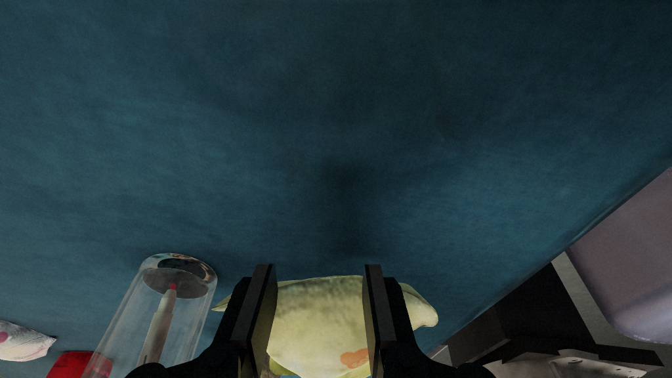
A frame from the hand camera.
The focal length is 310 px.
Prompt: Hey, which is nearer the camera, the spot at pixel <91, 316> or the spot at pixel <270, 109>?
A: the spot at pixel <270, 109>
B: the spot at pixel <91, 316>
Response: A: the spot at pixel <270, 109>

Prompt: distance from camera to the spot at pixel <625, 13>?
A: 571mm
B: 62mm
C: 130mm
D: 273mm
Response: C: 130mm

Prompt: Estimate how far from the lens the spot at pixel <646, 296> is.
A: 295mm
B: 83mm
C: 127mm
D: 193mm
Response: A: 295mm

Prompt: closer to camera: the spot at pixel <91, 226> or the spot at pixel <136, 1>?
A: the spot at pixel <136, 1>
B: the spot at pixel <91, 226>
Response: A: the spot at pixel <136, 1>

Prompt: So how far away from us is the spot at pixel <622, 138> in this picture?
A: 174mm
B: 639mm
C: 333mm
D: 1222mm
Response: A: 174mm

